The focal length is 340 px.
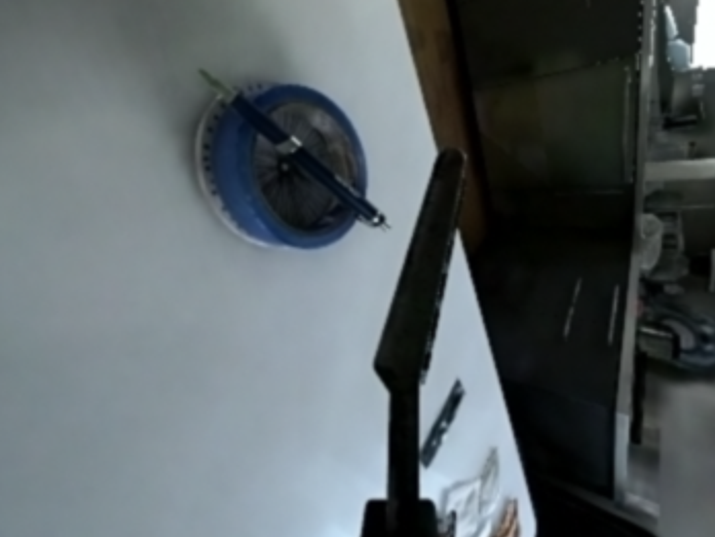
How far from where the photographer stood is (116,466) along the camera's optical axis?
188 mm

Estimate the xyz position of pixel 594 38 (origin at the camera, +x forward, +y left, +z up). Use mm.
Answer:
(1271, -1054, 1014)

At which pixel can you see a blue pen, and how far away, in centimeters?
(278, 134), 17.6 centimeters

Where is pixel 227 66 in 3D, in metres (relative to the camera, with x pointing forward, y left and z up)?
(0.197, 0.069, 0.115)

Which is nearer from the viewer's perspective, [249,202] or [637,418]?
[249,202]

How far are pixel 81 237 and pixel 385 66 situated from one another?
25.0 centimetres

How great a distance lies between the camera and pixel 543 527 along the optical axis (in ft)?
3.400

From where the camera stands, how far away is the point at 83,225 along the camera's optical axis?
0.544 ft

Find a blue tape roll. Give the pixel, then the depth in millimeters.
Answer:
[257, 223], 188 millimeters

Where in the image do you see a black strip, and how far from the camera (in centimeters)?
(432,441), 40.8 centimeters

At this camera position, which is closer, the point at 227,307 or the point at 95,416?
the point at 95,416

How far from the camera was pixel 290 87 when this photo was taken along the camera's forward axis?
18.9 centimetres

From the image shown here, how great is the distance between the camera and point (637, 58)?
121.9cm

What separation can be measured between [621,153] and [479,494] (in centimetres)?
172.1

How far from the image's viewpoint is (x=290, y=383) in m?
0.254

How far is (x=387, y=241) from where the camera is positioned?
31.4 cm

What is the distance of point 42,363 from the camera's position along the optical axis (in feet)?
0.538

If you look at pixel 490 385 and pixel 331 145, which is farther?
pixel 490 385

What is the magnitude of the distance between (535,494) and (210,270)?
1355 millimetres

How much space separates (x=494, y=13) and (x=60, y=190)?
6.342 ft
